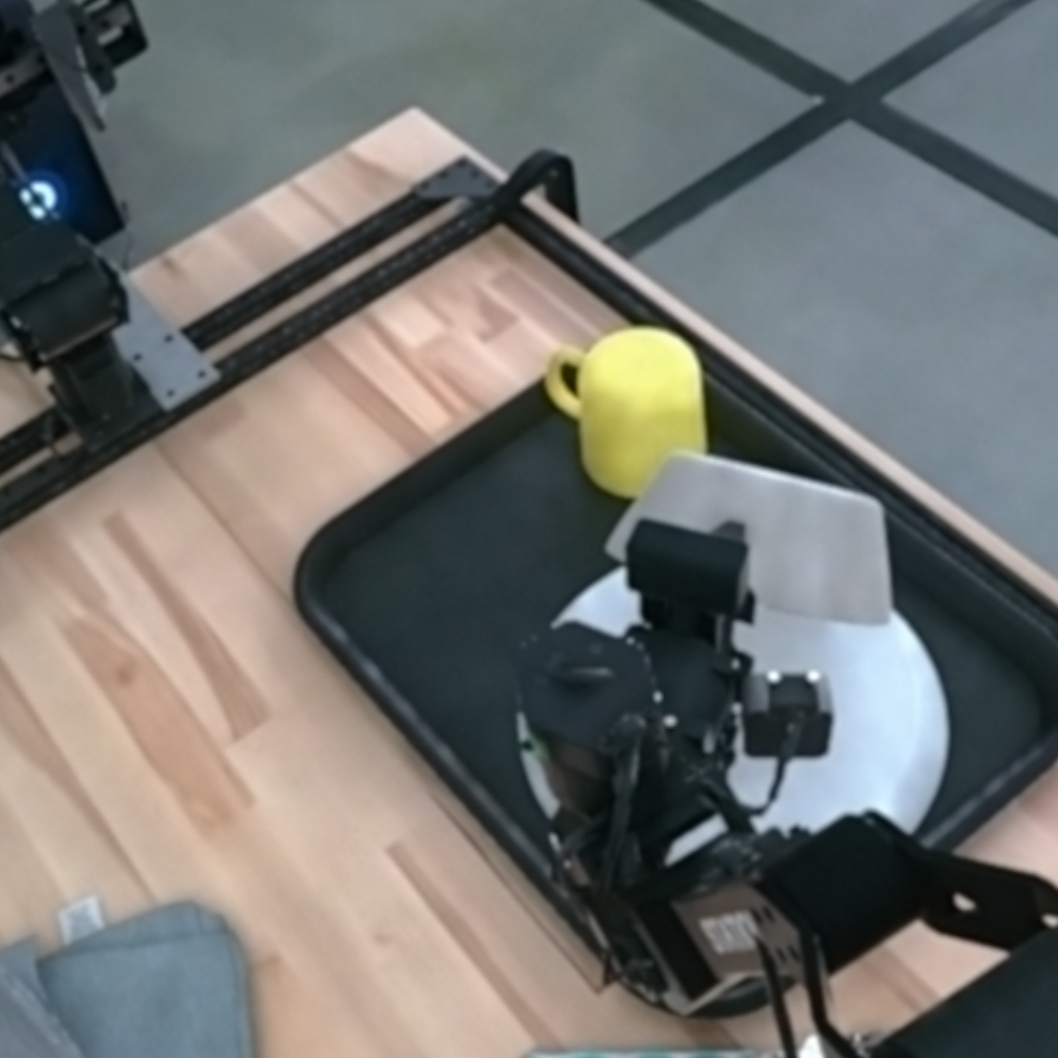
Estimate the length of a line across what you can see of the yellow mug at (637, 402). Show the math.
True size: about 9.1 cm
Opposite edges: (581, 430), (697, 373)
Size in the image = sqrt((697 - 581)^2 + (430 - 373)^2) = 129 px
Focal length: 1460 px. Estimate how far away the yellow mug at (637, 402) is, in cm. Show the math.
Distance from the camera = focal length * true size / size in the image = 1460 * 9.1 / 129 = 103.0 cm
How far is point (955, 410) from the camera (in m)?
2.091
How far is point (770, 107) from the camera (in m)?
2.556
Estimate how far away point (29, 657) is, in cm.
104.2
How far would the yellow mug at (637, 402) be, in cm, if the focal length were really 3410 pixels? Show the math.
Distance from the camera = focal length * true size / size in the image = 3410 * 9.1 / 129 = 240.6 cm
